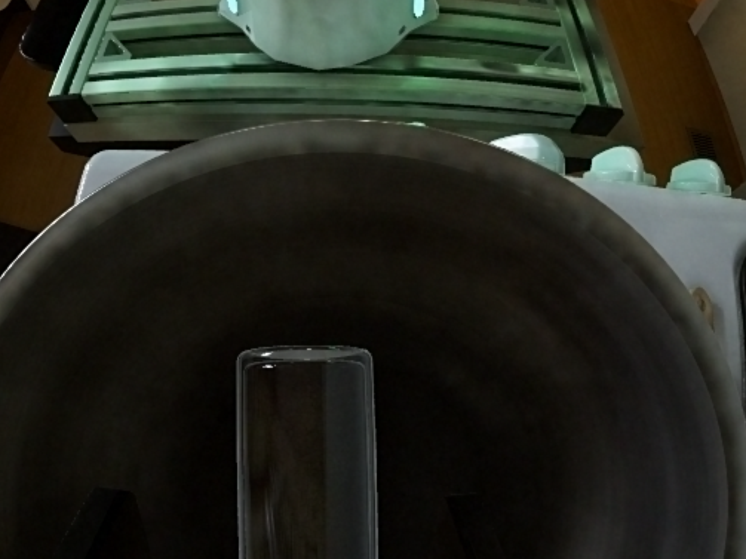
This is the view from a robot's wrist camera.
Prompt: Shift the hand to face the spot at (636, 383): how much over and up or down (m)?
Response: Needs 0.081 m to the right and 0.017 m up to point at the spot at (636, 383).

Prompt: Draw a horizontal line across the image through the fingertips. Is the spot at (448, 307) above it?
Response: Yes.

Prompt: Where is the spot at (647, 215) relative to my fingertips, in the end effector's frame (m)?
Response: Using the gripper's own axes, the move from the fingertips to the spot at (647, 215) is 0.172 m to the right, 0.041 m up and 0.132 m forward.

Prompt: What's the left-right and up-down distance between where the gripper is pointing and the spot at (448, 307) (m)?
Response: Just 0.045 m to the right and 0.022 m up.

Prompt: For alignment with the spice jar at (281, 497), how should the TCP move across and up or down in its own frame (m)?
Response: The in-plane displacement from the gripper axis to the spice jar at (281, 497) amounts to 0.003 m to the left and 0.017 m down.

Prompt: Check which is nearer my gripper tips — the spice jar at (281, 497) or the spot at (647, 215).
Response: That would be the spice jar at (281, 497).

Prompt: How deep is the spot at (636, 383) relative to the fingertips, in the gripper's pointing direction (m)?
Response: The spot at (636, 383): 0.015 m.

